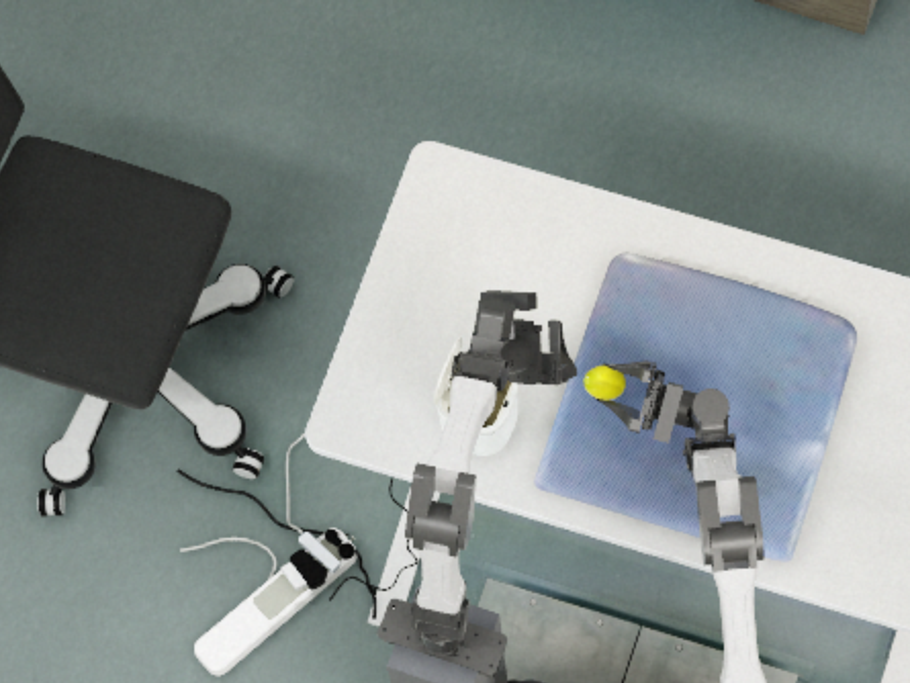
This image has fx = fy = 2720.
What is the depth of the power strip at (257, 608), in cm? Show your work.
Actual size ~ 36.4 cm
Edges: (198, 660), (346, 533)
Apparent size = sqrt((346 - 198)**2 + (660 - 533)**2) = 195 px
Distance = focal length * actual size / apparent size = 2720 * 36.4 / 195 = 507.7 cm
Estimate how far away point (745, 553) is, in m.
4.066
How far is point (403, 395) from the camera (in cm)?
454.2
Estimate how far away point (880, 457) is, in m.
4.479
